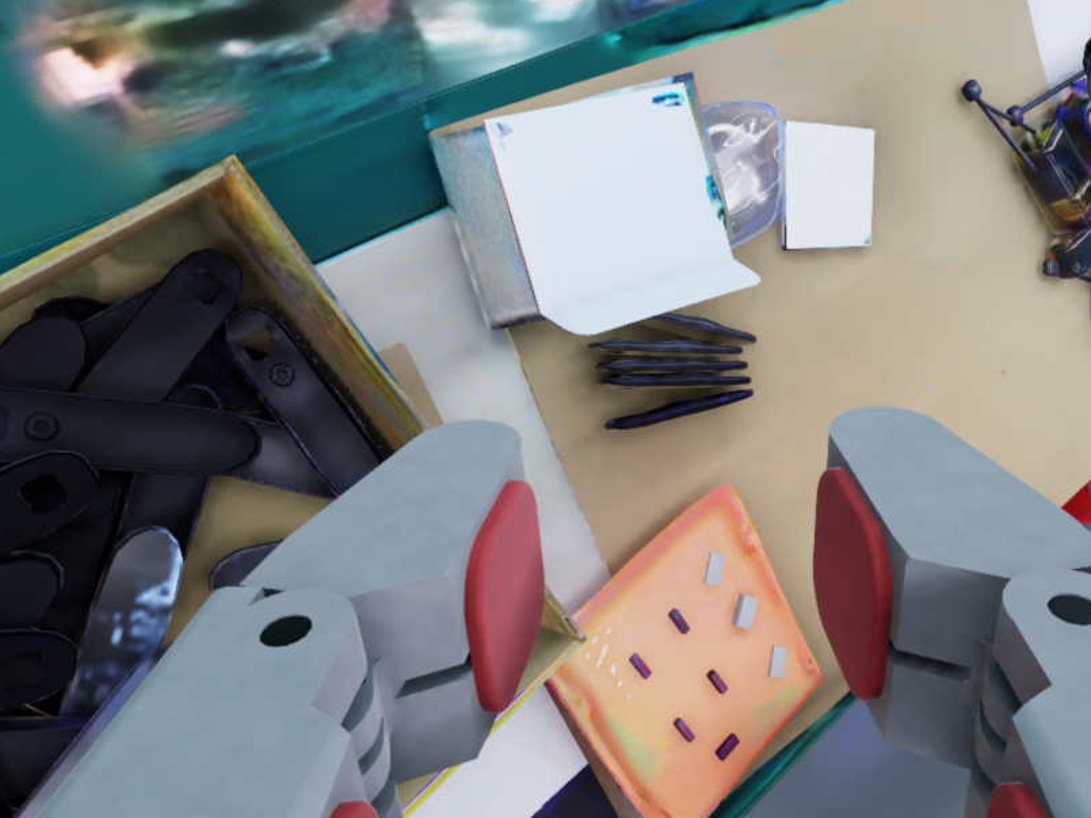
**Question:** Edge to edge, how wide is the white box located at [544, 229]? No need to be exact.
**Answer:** 15 cm.

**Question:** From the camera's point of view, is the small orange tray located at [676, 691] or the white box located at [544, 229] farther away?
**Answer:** The small orange tray.

